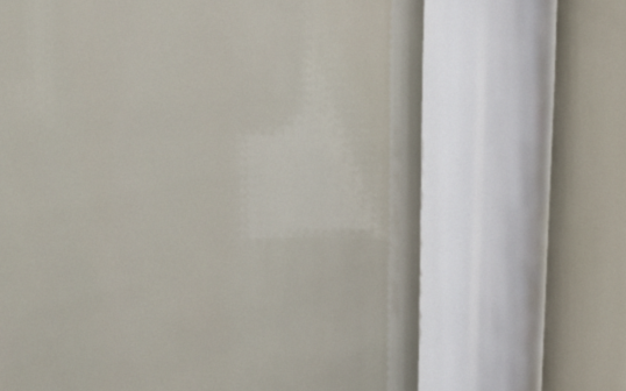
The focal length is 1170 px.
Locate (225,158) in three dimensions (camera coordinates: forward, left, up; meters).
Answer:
(0.092, 0.007, 0.003)

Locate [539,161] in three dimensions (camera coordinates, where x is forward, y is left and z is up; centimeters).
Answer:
(8.6, -1.7, 0.3)

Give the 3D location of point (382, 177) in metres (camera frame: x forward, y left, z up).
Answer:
(0.094, -0.006, 0.001)

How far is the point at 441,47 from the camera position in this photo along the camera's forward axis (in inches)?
3.35

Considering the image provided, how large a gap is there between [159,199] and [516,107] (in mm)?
28

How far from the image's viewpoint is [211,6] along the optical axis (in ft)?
0.293

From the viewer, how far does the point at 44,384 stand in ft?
0.303

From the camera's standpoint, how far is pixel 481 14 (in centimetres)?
8.3

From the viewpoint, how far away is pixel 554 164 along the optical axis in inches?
3.79

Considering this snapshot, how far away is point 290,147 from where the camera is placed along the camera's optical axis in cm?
9.2

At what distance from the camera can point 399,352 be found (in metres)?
0.097

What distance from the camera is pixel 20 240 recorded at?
0.090 metres

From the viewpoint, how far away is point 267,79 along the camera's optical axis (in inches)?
3.58
